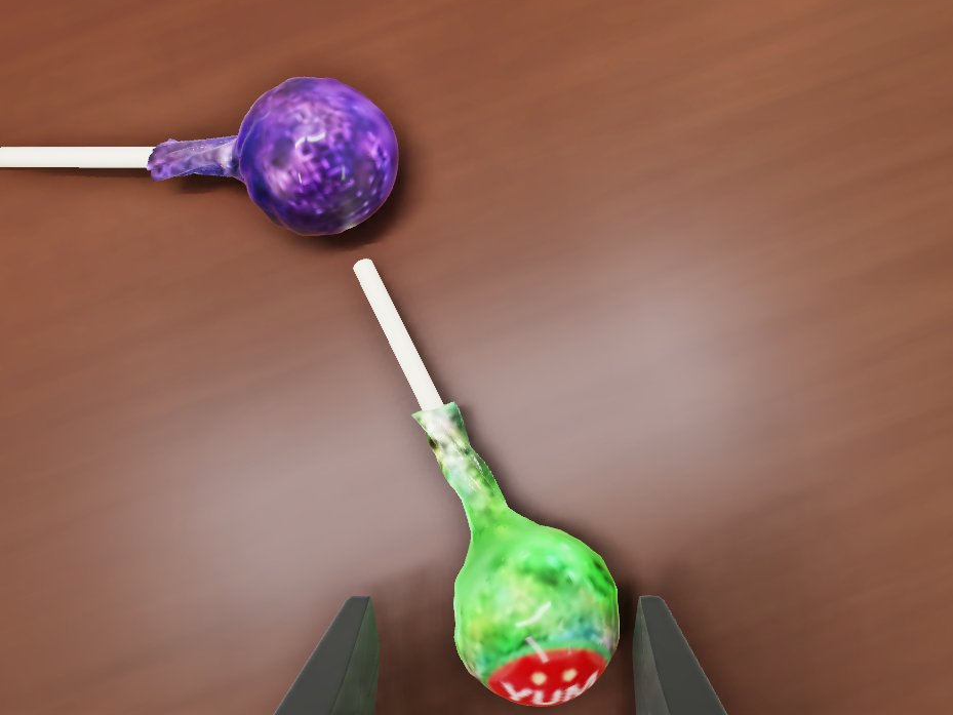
sideways offset the purple lollipop at x=311, y=137 vs gripper
A rough figure will do. Tell me briefly.
Should be 0.03m to the left.

sideways offset the spot at pixel x=914, y=603 vs gripper
A rough figure will do. Tell me briefly.
Should be 0.07m to the right.

sideways offset the spot at pixel x=806, y=62 vs gripper
A rough figure will do. Tell me briefly.
Should be 0.06m to the right.

sideways offset the spot at pixel x=708, y=578 vs gripper
A rough figure will do. Tell me briefly.
Should be 0.03m to the right.

How far in front of the tool tip does the purple lollipop at x=311, y=137 sit along the approach axis, ignoring sideways offset? A rough figure will do. Tell me briefly.
0.05m or so.

